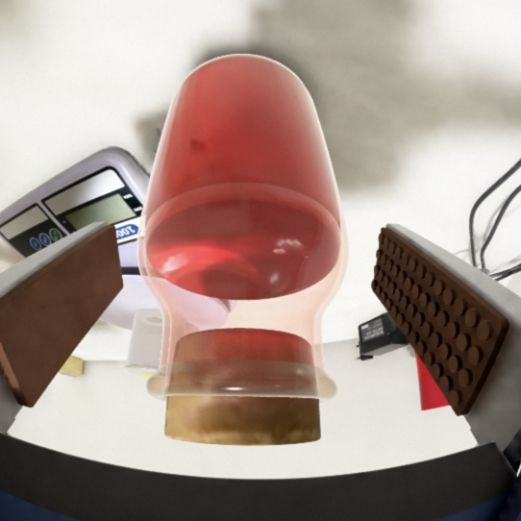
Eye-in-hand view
left or right of the gripper, the dark grey cable @ (490, 235)? Tell me briefly.

Right!

which one closer to gripper, the spot at pixel (508, 165) or the spot at pixel (329, 145)? Tell me briefly.

The spot at pixel (329, 145), it's closer.

In the tool frame, what's the up-or-down component of the offset to the spot at pixel (3, 159) from the tool axis? Tell me briefly.

3.6 centimetres up relative to the gripper axis.

Give the lateral move that would center the gripper on the spot at pixel (3, 159). Tell me briefly.

Around 16.2 centimetres to the left.

How far forward until the jaws are level with the dark grey cable @ (490, 235)? Tell me briefly.

About 11.2 centimetres.

